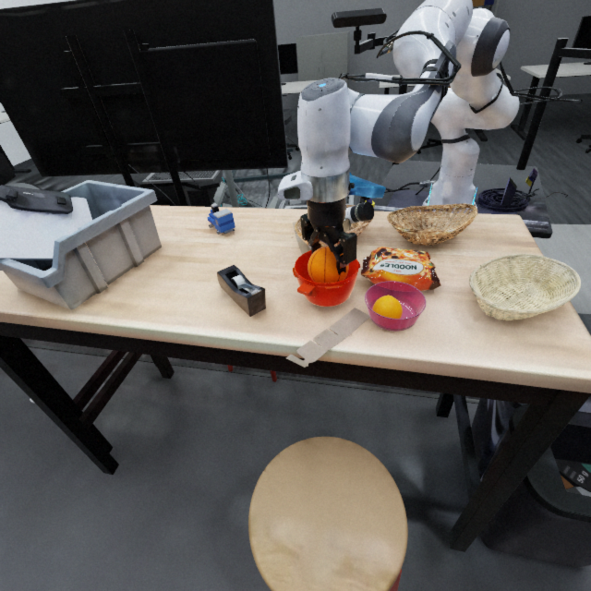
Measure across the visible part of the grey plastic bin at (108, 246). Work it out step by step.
Actual size ≈ 41.8 cm
Opposite edges: (17, 287), (153, 190)
Size in the image = √((153 − 17)² + (287 − 190)²) = 167 px
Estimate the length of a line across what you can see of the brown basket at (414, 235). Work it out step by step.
Actual size ≈ 18.5 cm
Opposite edges: (394, 227), (470, 222)
Size in the image = √((470 − 394)² + (227 − 222)²) = 76 px
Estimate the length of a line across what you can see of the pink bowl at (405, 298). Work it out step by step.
Actual size ≈ 11.5 cm
Opposite edges: (366, 306), (425, 306)
Size in the image = 425 − 366 = 59 px
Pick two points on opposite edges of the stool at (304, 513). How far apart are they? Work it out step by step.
Actual size ≈ 32.5 cm
Opposite edges: (249, 513), (406, 513)
Size in the image = 406 − 249 = 157 px
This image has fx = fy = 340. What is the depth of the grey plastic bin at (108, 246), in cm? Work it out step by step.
Distance = focal length × actual size / size in the image = 340 × 41.8 / 167 = 85.1 cm
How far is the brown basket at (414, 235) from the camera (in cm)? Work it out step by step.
Distance = focal length × actual size / size in the image = 340 × 18.5 / 76 = 82.8 cm
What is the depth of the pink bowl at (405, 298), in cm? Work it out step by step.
Distance = focal length × actual size / size in the image = 340 × 11.5 / 59 = 66.3 cm
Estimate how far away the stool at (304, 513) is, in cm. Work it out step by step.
Distance = focal length × actual size / size in the image = 340 × 32.5 / 157 = 70.4 cm
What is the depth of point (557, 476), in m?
0.868
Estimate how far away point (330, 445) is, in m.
0.825
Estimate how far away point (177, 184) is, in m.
2.056
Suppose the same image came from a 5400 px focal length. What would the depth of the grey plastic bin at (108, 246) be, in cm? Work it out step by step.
Distance = focal length × actual size / size in the image = 5400 × 41.8 / 167 = 1351.6 cm
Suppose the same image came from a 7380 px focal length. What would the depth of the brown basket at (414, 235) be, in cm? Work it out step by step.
Distance = focal length × actual size / size in the image = 7380 × 18.5 / 76 = 1796.4 cm
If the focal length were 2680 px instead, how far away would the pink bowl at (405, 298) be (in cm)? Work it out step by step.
Distance = focal length × actual size / size in the image = 2680 × 11.5 / 59 = 522.4 cm
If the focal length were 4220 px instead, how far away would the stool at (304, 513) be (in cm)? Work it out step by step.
Distance = focal length × actual size / size in the image = 4220 × 32.5 / 157 = 873.6 cm
